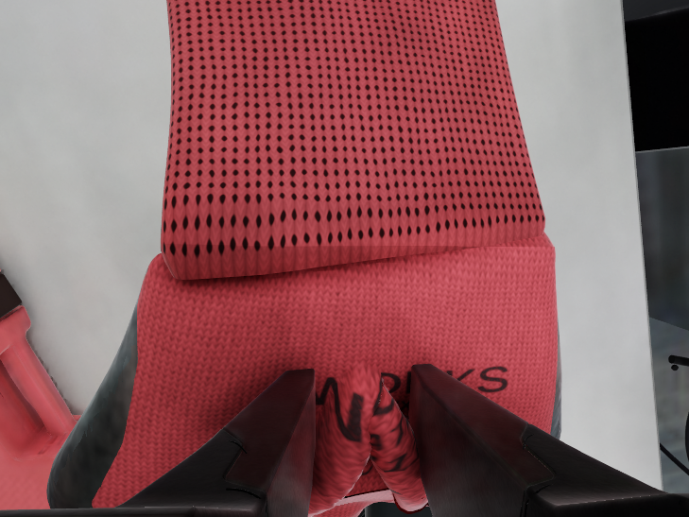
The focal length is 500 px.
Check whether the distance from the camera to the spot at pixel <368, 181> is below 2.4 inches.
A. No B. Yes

A.

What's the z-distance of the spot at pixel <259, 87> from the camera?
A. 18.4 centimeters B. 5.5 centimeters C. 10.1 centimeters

C.

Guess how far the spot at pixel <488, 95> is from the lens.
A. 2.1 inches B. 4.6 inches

B.

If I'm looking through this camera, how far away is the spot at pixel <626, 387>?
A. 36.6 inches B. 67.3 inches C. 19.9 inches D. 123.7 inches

C.

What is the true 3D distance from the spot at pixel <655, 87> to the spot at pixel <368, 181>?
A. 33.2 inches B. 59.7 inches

A.

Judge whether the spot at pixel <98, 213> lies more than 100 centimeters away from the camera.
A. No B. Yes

A.

